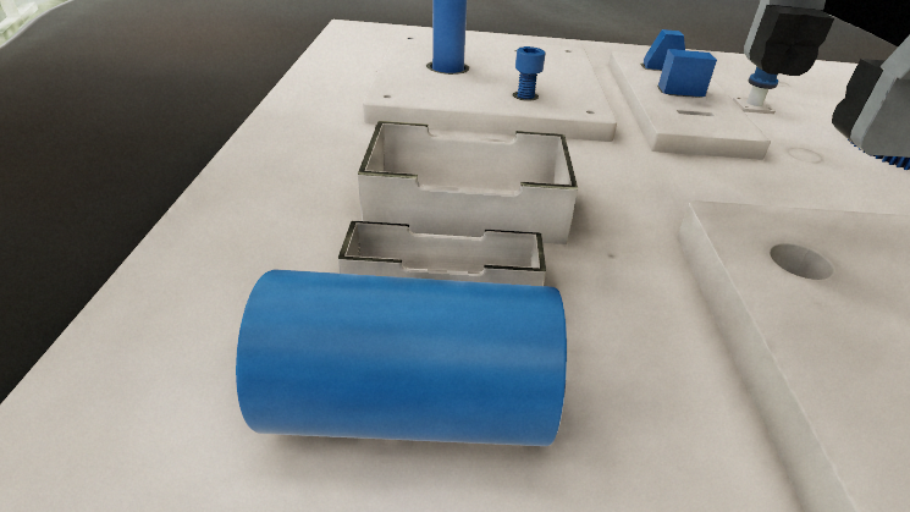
Question: Looking at the picture, what's the actual width of the large blue cylinder at (373, 367)?
(A) 3.1cm
(B) 4.4cm
Answer: A

Question: What's the distance to the large blue cylinder at (373, 367) from the camera position?
(A) 6.0cm
(B) 9.4cm
(C) 3.8cm
Answer: B

Question: How long do you think the large blue cylinder at (373, 367) is?
(A) 5.7cm
(B) 3.7cm
Answer: A

